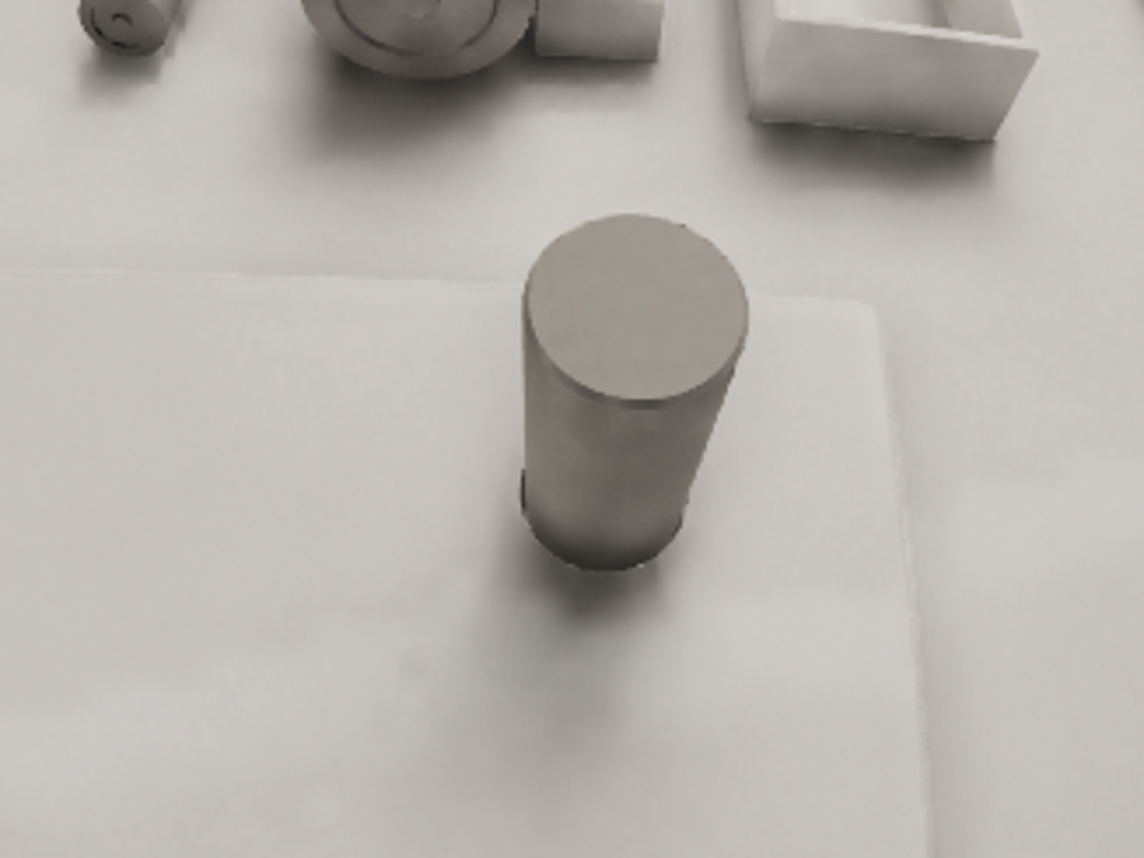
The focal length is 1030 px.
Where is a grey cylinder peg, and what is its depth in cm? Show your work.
Position in the image: (634, 344)
Opposite edges: (524, 392), (726, 392)
Apparent size = 726 - 524 = 202 px
Physical size ≈ 1.5 cm
Distance from the camera = focal length · physical size / apparent size = 1030 · 1.5 / 202 = 7.6 cm
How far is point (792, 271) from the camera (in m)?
0.134
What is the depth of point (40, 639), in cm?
8.9
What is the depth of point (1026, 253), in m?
0.139
